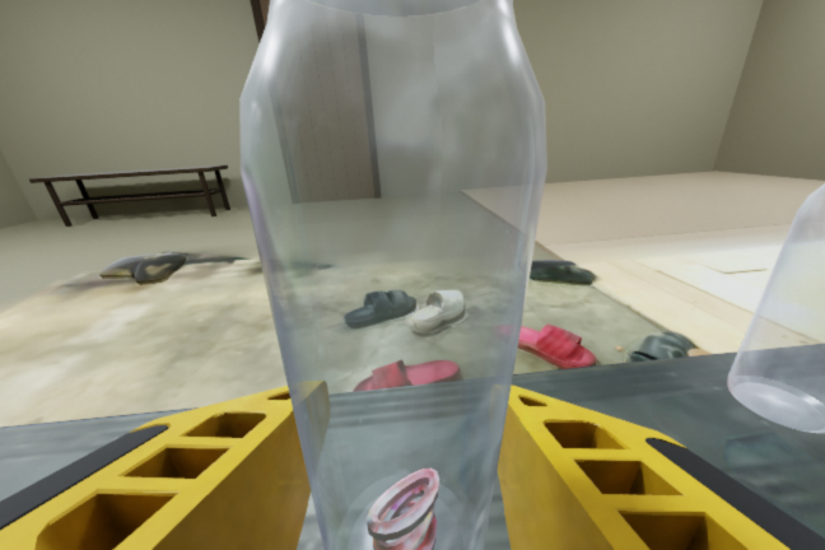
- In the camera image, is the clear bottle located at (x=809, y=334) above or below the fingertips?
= above
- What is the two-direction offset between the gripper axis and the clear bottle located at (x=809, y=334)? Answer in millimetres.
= 186 right, 18 down
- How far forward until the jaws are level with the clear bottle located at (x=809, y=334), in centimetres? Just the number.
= 6.3
